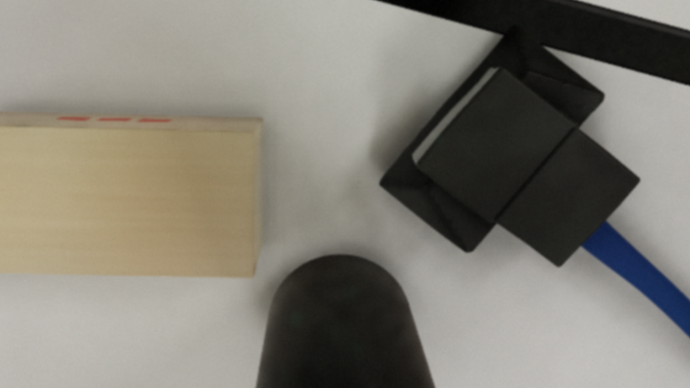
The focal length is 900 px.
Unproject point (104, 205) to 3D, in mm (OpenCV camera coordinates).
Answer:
(-106, 5, 395)

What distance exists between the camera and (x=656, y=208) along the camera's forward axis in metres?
0.463

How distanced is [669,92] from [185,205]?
0.246 meters

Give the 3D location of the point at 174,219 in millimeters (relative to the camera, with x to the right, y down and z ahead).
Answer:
(-76, 12, 398)

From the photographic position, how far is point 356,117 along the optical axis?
451 millimetres

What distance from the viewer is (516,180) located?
413mm

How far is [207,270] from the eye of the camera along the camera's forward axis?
402 mm

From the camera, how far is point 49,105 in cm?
44.7

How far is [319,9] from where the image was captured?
0.442m

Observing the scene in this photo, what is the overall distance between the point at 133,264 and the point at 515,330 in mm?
203

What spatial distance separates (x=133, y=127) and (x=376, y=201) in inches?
5.16

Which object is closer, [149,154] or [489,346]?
[149,154]

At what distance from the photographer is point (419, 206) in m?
0.429

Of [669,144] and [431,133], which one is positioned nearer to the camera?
[431,133]

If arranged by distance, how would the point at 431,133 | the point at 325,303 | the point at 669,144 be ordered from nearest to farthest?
the point at 325,303, the point at 431,133, the point at 669,144

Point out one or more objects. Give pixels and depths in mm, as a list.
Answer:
- wooden box (90, 208): 396 mm

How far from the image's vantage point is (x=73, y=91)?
446 millimetres

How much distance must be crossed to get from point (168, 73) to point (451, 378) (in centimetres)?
21.7
